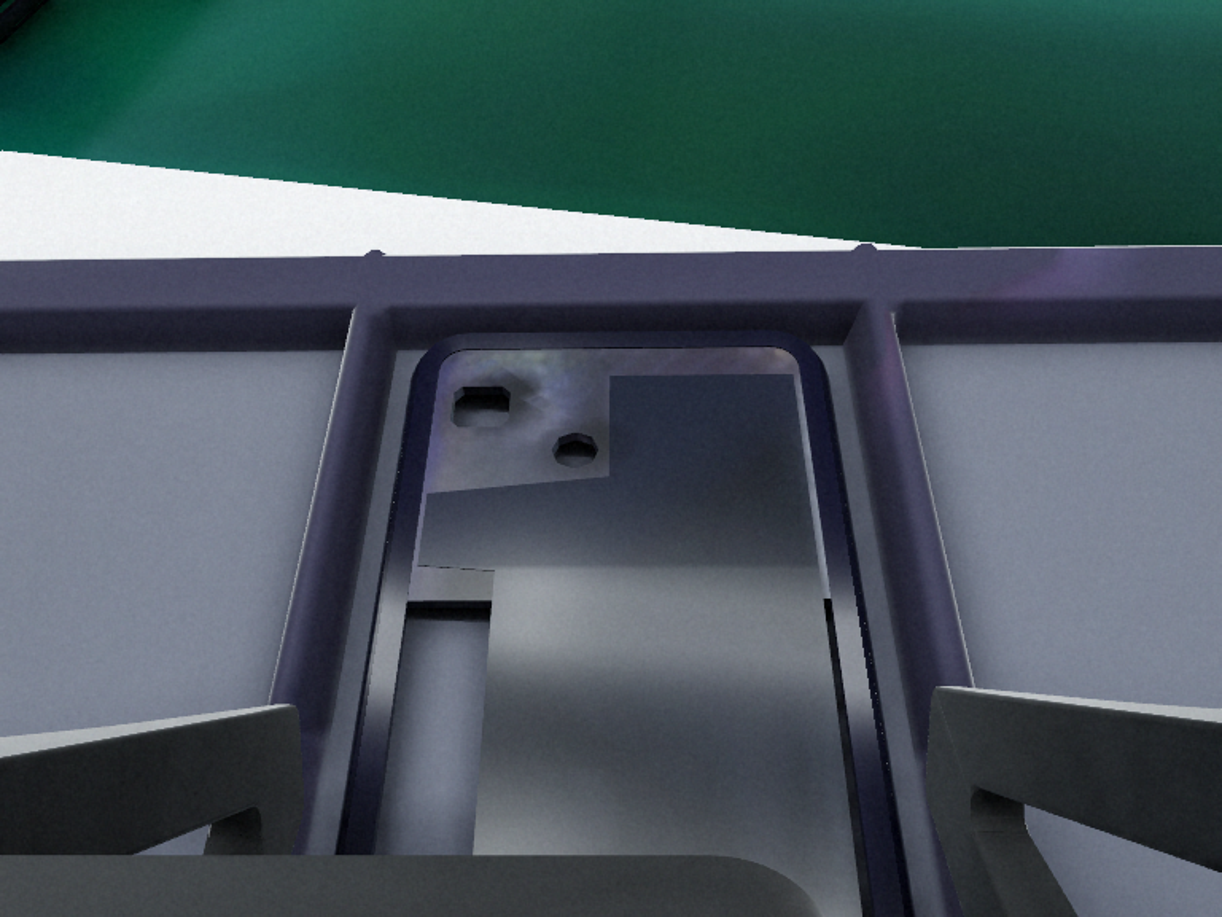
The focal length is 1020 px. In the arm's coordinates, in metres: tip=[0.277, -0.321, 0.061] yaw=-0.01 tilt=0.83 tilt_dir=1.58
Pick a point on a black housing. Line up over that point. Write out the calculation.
Black housing: at (632, 618)
Spot straight below the gripper: (613, 782)
Offset right in the picture ≈ 0.003 m
Offset up in the picture ≈ 0.024 m
Picture right, in the arm's axes = (cos(yaw), sin(yaw)) = (cos(-0.01), sin(-0.01)) = (1.000, -0.010)
Picture up, in the arm's axes = (-sin(yaw), cos(yaw)) = (0.010, 1.000)
Move = offset right × picture right + offset up × picture up = 0.003 × (1.000, -0.010) + 0.024 × (0.010, 1.000) = (0.003, 0.024) m
Goal = tip + move = (0.277, -0.321) + (0.003, 0.024) = (0.280, -0.297) m
Distance to move = √(0.003² + 0.024²) = 0.024 m
Lined up to begin with (within 0.02 m)? 0.024 ≥ 0.02, so no
